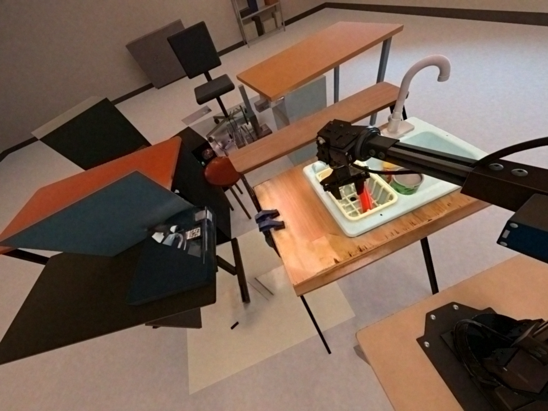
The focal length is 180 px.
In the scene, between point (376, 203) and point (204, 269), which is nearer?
point (376, 203)

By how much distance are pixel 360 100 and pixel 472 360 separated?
73.3 centimetres

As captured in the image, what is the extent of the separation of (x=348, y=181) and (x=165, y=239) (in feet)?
2.287

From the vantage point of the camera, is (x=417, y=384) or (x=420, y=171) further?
(x=417, y=384)

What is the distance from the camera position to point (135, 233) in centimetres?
75.6

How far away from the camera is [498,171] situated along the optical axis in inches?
6.19

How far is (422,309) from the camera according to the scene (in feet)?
1.267

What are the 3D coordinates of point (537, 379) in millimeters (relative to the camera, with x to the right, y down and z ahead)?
(318, 211, 222)

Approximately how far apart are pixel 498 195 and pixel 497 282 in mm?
386

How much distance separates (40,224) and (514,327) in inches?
41.76

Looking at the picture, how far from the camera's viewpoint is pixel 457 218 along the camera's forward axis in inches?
18.15

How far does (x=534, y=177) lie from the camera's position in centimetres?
14.4

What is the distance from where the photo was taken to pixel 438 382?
325 millimetres

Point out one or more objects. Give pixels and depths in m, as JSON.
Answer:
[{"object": "light blue toy sink", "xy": [391, 213], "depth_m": 0.414}, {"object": "faucet", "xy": [404, 129], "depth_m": 0.536}, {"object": "yellow dish rack", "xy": [382, 183], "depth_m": 0.456}, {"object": "stool", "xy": [218, 176], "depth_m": 1.272}]

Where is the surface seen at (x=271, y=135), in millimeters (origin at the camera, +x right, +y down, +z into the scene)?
(-9, -265, 691)

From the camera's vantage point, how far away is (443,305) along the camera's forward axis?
381 mm

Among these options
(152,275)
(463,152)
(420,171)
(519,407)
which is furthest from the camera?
(152,275)

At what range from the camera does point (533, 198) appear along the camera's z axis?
0.440 ft
